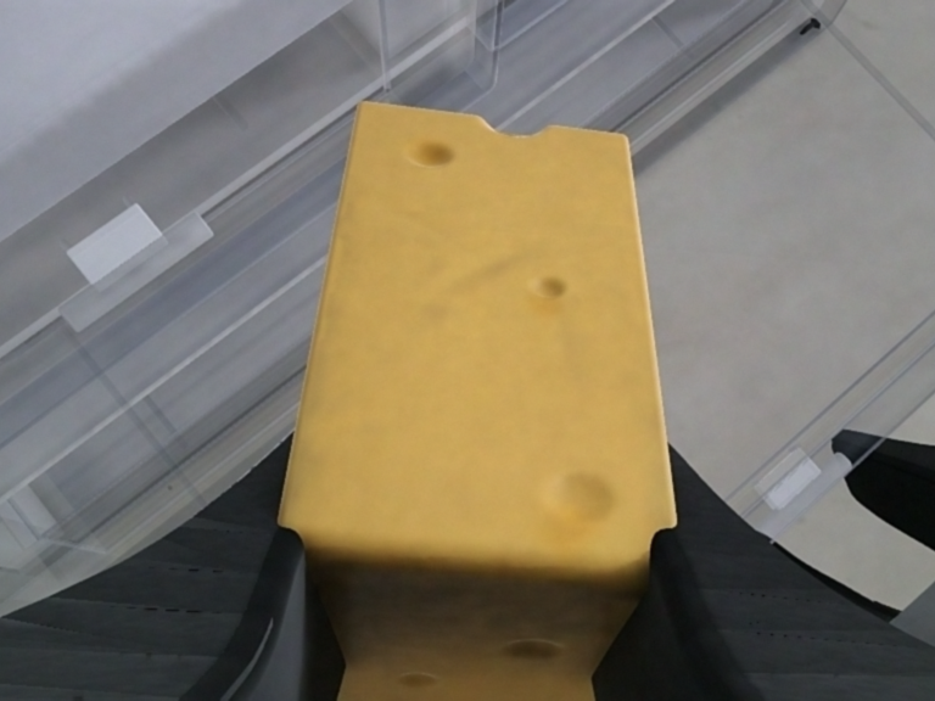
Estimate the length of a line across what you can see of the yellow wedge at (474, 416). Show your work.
Physical span ≈ 3.3 cm
Edge pixels: (302, 394), (666, 441)
Apparent span = sqrt((666 - 302)^2 + (441 - 394)^2) = 367 px
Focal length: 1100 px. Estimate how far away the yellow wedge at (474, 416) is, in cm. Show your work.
Depth = focal length * physical span / apparent span = 1100 * 3.3 / 367 = 9.9 cm
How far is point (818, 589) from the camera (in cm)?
8.3
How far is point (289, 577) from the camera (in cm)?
8.2
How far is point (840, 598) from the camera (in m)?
0.082
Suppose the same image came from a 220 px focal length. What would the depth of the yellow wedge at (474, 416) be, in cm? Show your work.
Depth = focal length * physical span / apparent span = 220 * 3.3 / 367 = 2.0 cm
